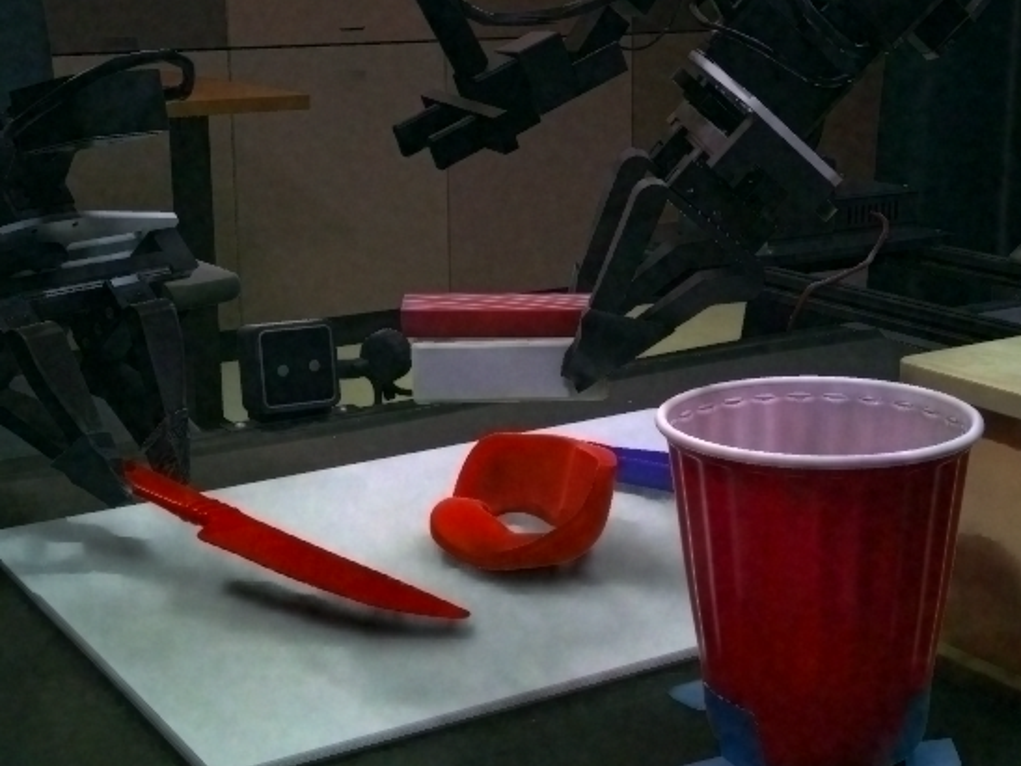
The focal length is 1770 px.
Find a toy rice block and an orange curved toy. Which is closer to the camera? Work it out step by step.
Toy rice block: at (449, 369), depth ≈ 63.6 cm
Orange curved toy: at (548, 474), depth ≈ 76.8 cm
Compare the depths: 63.6 < 76.8
Closer: toy rice block
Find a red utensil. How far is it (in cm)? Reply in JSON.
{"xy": [239, 539], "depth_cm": 68.2}
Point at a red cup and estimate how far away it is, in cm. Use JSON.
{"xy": [848, 494], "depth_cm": 50.8}
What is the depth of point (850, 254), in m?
1.34
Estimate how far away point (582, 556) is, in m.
0.73
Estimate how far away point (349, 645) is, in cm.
64.1
